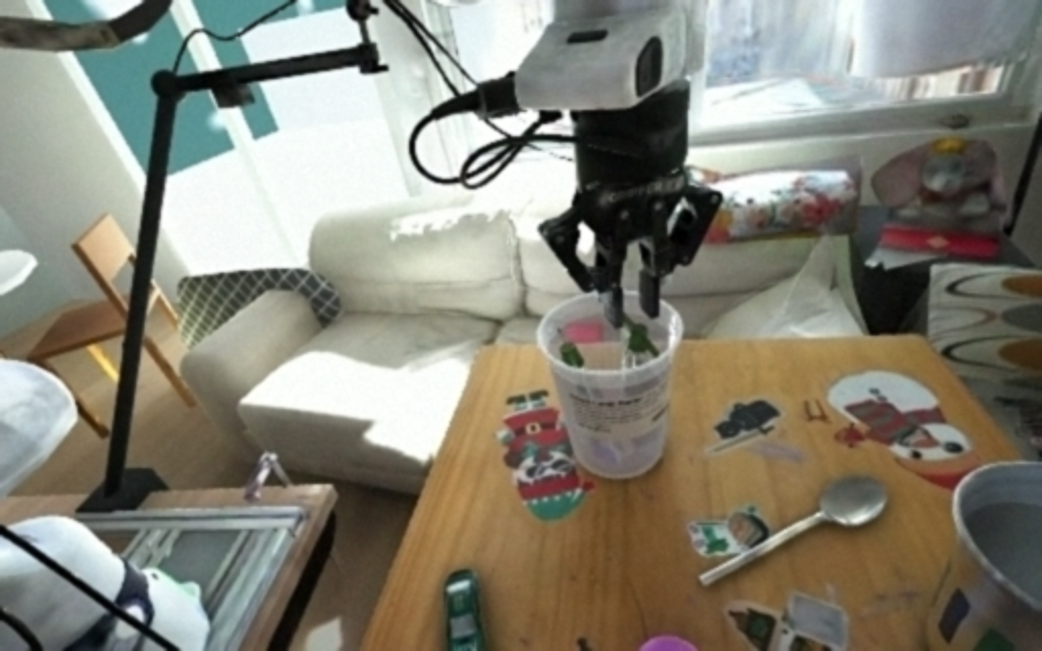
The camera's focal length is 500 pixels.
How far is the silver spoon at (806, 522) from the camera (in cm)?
39.7
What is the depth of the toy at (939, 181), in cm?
129.5
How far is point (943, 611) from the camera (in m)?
0.279
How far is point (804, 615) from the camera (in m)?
0.334
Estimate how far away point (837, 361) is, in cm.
52.6
